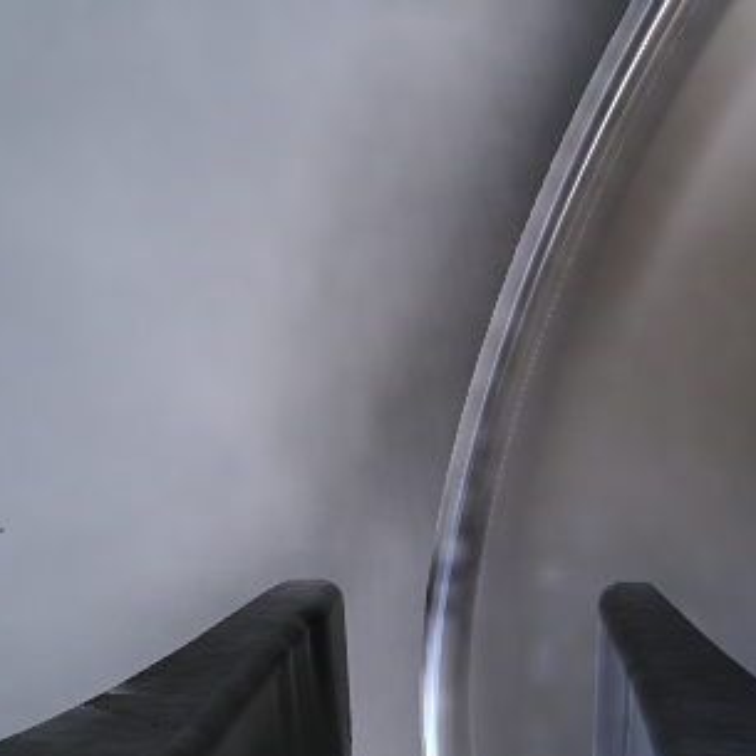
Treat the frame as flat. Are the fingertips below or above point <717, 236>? below
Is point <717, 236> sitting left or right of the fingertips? right
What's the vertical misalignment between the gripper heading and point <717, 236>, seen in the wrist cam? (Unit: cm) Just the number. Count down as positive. -4.3
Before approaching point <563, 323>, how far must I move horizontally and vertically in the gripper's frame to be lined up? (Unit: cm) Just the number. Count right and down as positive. [1.0, -3.5]
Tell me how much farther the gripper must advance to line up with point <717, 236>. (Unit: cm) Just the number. 2.5
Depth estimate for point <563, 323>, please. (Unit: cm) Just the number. 12.0
